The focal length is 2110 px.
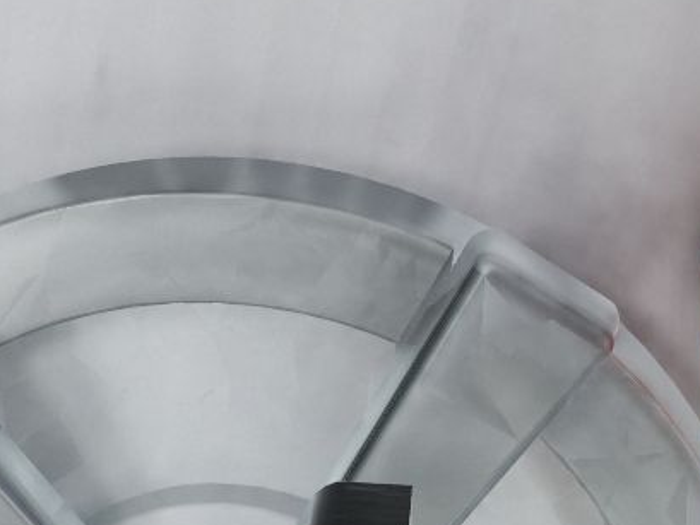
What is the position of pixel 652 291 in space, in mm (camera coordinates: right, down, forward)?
(35, 3, 244)

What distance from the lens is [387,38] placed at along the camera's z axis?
0.24 metres

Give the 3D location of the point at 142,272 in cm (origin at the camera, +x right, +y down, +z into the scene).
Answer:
(-2.3, 0.1, 23.6)

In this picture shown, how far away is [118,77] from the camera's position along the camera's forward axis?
0.792 ft

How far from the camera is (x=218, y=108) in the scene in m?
0.24

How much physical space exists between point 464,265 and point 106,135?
0.155 ft

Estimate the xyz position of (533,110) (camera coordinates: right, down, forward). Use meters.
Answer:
(0.021, -0.017, 0.238)

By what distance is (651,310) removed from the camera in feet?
0.80

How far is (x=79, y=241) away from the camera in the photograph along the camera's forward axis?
0.24 m

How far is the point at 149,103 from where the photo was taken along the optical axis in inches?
9.53

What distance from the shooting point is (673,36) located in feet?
0.77

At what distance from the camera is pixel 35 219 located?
0.24 m

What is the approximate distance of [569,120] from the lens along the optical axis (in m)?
0.24
